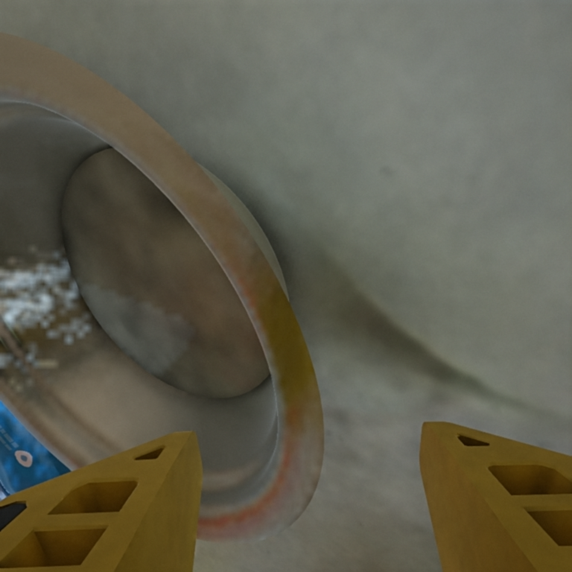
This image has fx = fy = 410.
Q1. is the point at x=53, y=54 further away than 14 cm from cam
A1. Nope

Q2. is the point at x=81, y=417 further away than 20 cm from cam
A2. Nope

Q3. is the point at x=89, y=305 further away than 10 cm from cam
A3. Yep

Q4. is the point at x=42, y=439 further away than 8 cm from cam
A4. Yep

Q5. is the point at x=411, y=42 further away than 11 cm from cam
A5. Nope

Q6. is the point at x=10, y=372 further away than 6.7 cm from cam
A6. Yep

